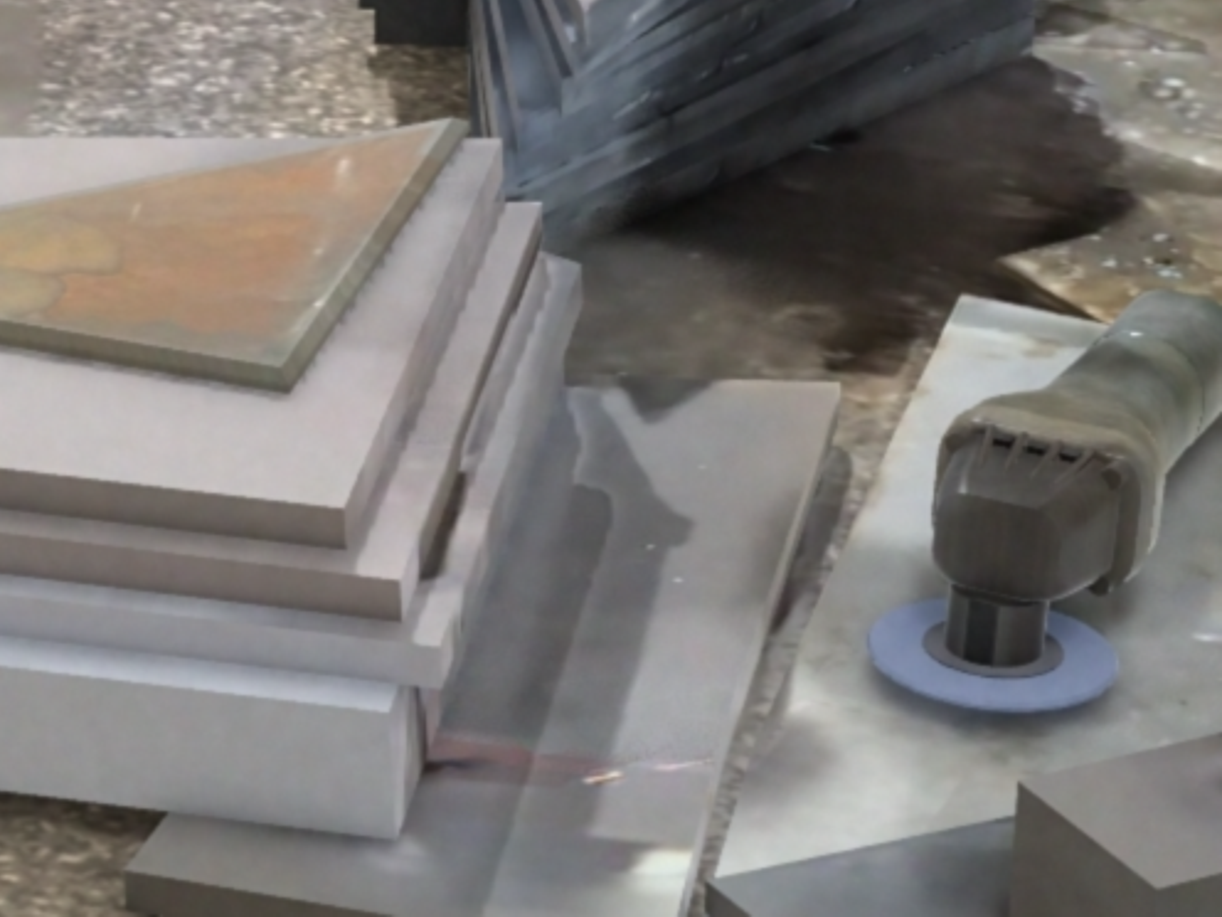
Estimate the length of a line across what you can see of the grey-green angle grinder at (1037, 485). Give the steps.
True size ≈ 9.0 cm
Opposite edges: (938, 446), (1157, 533)
Size in pixels = √((1157 − 938)² + (533 − 446)²) = 236 px
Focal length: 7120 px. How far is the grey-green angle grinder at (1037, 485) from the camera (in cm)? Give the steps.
Depth = focal length × true size ÷ size in pixels = 7120 × 9.0 ÷ 236 = 271.5 cm
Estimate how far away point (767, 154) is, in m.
3.09
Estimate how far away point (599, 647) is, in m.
2.71
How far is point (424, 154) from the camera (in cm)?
280.2
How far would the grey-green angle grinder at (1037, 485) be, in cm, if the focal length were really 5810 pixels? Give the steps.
Depth = focal length × true size ÷ size in pixels = 5810 × 9.0 ÷ 236 = 221.6 cm
